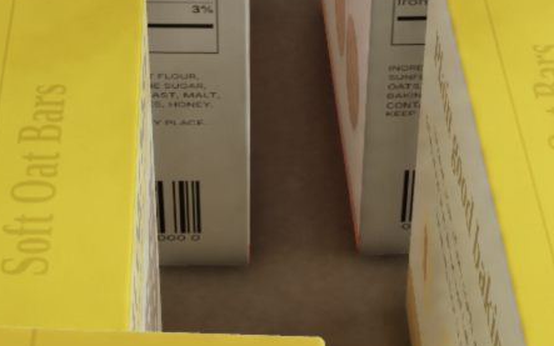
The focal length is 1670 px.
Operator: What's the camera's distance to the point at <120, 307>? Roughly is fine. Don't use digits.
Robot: Thirteen inches
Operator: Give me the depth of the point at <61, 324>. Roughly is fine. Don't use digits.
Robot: Twelve inches
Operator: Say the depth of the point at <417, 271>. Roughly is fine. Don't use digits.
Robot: Eighteen inches
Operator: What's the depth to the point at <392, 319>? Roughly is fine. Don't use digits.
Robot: Nineteen inches
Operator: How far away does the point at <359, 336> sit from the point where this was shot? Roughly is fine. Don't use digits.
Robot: Nineteen inches
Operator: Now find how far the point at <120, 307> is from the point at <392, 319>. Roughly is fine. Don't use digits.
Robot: Seven inches
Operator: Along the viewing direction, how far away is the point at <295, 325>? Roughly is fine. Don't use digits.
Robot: Nineteen inches
